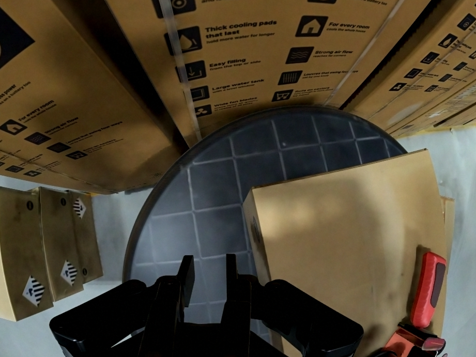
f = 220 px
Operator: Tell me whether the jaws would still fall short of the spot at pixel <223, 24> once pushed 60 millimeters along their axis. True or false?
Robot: True
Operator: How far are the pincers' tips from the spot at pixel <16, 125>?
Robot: 390 millimeters
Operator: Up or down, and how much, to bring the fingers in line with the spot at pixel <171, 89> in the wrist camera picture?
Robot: Up by 197 millimeters
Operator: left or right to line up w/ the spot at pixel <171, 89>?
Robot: Left
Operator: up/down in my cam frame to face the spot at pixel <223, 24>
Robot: Up
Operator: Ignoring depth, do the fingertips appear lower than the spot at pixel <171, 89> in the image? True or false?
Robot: True
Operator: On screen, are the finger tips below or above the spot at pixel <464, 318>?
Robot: Above
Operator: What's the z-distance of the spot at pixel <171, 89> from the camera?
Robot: 345 millimeters
